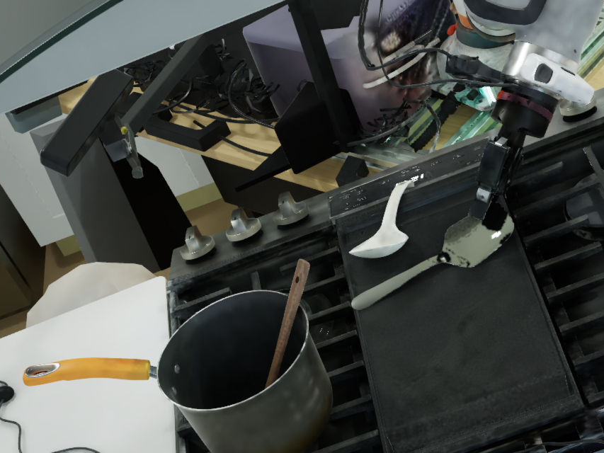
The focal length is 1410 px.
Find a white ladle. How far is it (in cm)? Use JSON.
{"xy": [381, 246], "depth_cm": 185.4}
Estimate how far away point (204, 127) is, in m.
2.643
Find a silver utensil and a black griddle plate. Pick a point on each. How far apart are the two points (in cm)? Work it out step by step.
Silver utensil: at (462, 244), depth ≈ 184.2 cm
Black griddle plate: at (420, 353), depth ≈ 173.0 cm
Difference in the image plane ≈ 14.7 cm
Depth difference = 184.2 - 173.0 = 11.2 cm
Distance = √(difference in the image plane² + depth difference²) = √(14.7² + 11.2²) = 18.5 cm
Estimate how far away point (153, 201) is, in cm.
305.1
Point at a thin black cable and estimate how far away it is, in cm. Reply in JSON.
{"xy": [5, 391], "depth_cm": 199.0}
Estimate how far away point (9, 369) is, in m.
2.050
